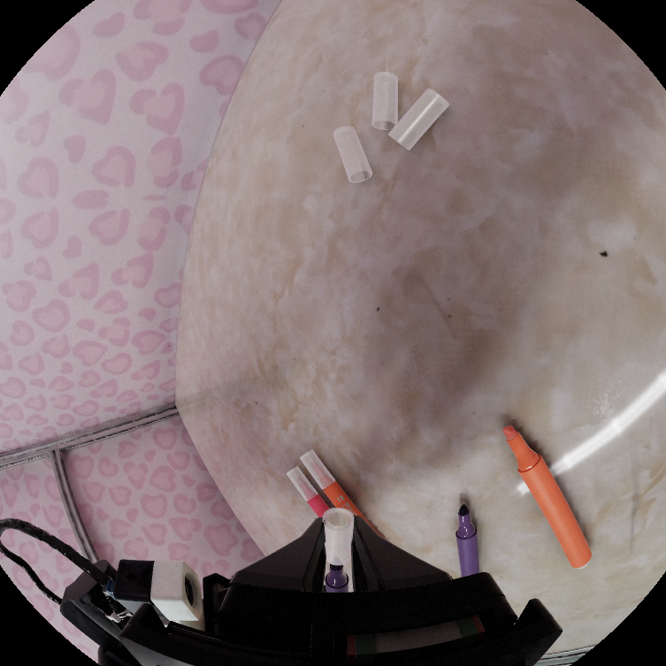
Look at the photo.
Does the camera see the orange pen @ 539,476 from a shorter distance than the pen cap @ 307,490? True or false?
true
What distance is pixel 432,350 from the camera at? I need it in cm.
approximately 15.1 centimeters
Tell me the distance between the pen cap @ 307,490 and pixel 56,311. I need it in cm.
approximately 47.0 centimeters
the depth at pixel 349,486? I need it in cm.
approximately 22.5 centimeters
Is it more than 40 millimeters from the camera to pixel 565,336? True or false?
true
